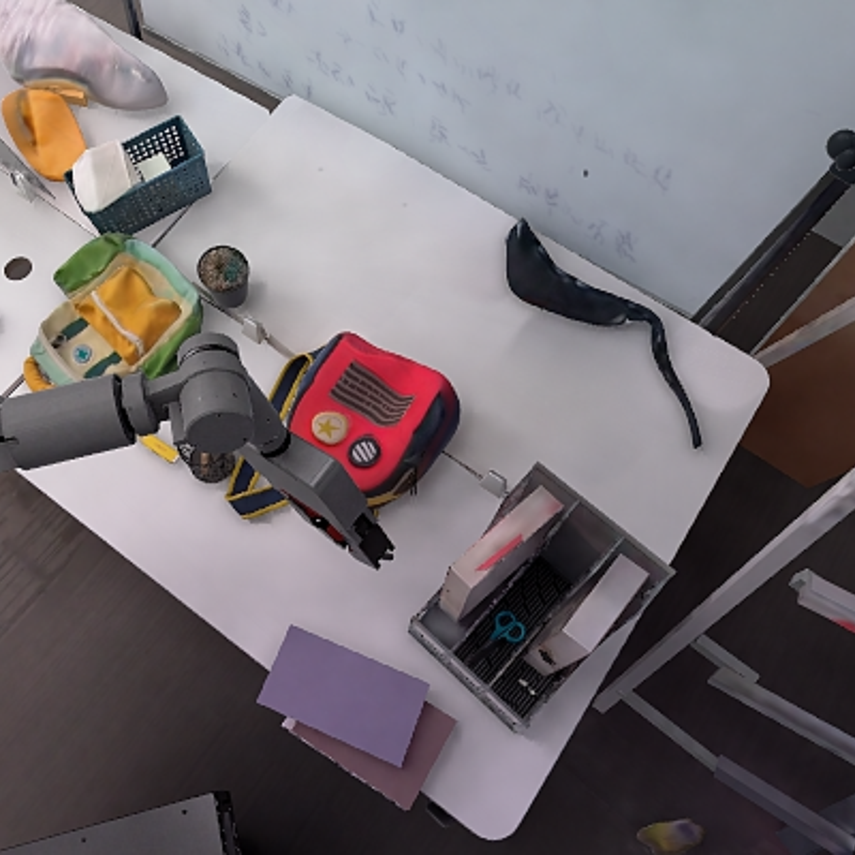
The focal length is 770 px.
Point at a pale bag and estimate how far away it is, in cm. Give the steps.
Pixel: (95, 65)
Edge pixels: (58, 93), (87, 17)
Size in pixels = √((87 - 58)² + (93 - 17)²) = 81 px
True size ≈ 18.3 cm
Distance from the camera = focal length × true size / size in pixels = 770 × 18.3 / 81 = 174.0 cm
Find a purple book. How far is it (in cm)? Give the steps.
Pixel: (332, 693)
Edge pixels: (273, 664), (414, 725)
Size in pixels = √((414 - 273)² + (725 - 664)²) = 154 px
True size ≈ 23.9 cm
Distance from the camera = focal length × true size / size in pixels = 770 × 23.9 / 154 = 119.5 cm
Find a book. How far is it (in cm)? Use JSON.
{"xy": [520, 531], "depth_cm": 108.8}
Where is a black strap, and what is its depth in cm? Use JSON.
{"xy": [537, 276], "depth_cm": 154.9}
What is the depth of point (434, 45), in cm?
143.8
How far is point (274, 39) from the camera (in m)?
1.713
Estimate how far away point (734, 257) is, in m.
1.383
